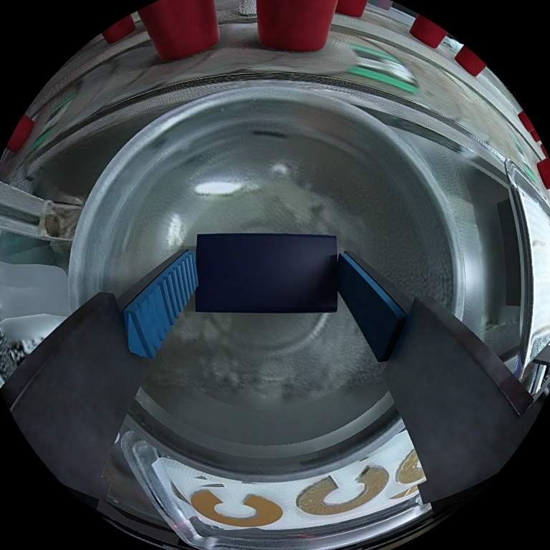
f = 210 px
What's the distance from my viewpoint to the dark blue block at column 287, row 263? Tell me briefly. Answer: Around 9 centimetres.
Compute the depth of the golden c-shaped ring at column 264, row 506 in camera coordinates. Tell me briefly. Answer: Around 10 centimetres.
Give me the range from the camera to the point at column 274, row 177. Tell me briefly. Answer: Depth: 11 centimetres.
In this image, which is closer: the point at column 289, row 494 or the point at column 218, row 475? Tell me briefly. Answer: The nearer one is the point at column 218, row 475.
What's the range from the camera to the point at column 242, row 422? Tell me briefly. Answer: Approximately 9 centimetres.
